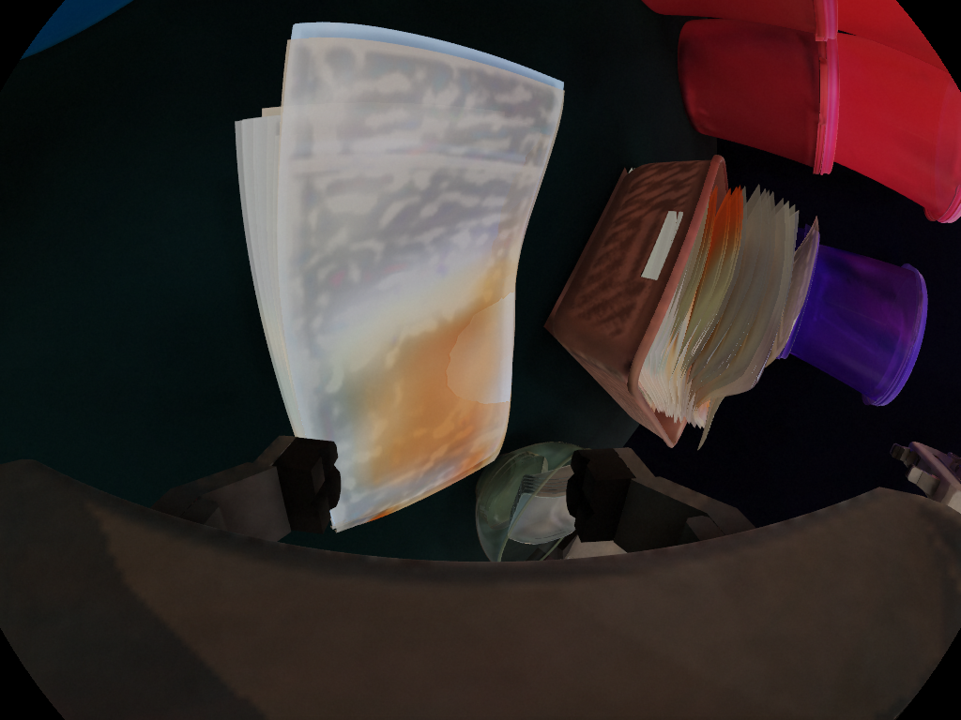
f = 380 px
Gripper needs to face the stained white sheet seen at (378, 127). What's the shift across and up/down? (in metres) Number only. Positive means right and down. (-0.019, -0.088)
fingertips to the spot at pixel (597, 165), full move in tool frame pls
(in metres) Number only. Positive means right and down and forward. (0.110, -0.134, 0.213)
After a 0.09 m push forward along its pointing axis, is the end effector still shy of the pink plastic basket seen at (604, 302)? Yes
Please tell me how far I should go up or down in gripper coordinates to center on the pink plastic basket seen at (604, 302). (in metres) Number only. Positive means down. -0.025
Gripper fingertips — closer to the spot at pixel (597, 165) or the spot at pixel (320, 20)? spot at pixel (320, 20)
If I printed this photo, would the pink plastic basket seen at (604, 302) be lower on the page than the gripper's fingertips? No
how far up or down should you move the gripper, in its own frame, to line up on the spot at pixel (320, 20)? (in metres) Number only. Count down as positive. -0.163
